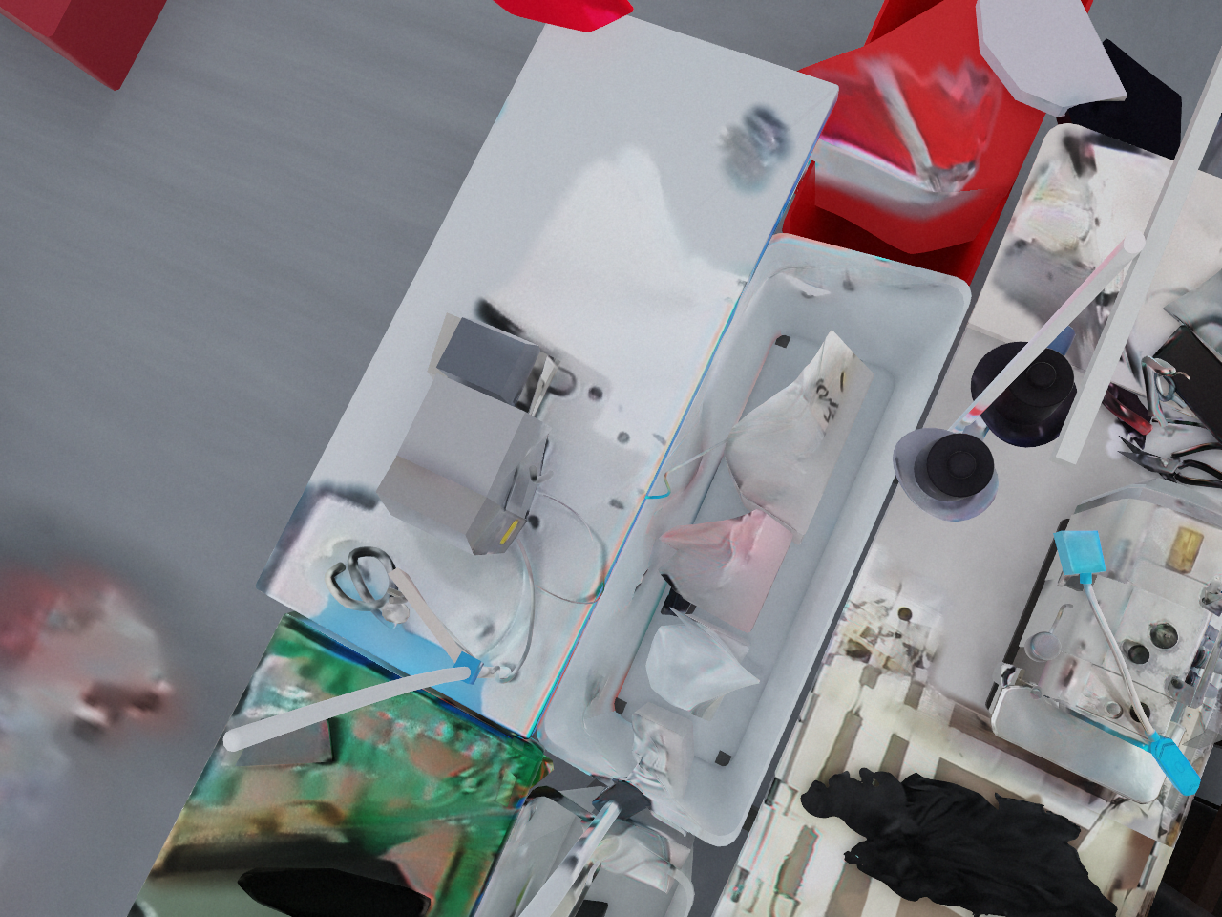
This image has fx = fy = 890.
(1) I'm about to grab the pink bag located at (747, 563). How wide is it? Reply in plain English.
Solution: Side to side, the width of the pink bag located at (747, 563) is about 0.20 meters.
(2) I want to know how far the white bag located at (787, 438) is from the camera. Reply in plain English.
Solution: The image puts the white bag located at (787, 438) at a depth of 1.48 meters.
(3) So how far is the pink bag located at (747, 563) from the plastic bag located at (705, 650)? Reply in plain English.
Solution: Between the pink bag located at (747, 563) and the plastic bag located at (705, 650), the distance is 0.17 meters.
